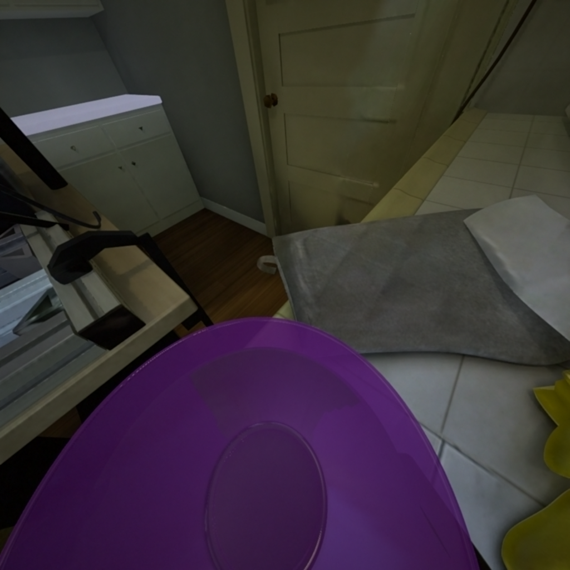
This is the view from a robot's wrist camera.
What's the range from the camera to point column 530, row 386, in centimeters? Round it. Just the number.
16
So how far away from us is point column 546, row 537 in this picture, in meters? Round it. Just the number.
0.11
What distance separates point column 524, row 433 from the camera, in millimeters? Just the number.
144
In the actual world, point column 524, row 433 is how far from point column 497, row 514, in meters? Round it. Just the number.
0.06
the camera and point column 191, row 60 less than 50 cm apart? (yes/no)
no
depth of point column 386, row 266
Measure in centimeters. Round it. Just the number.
21
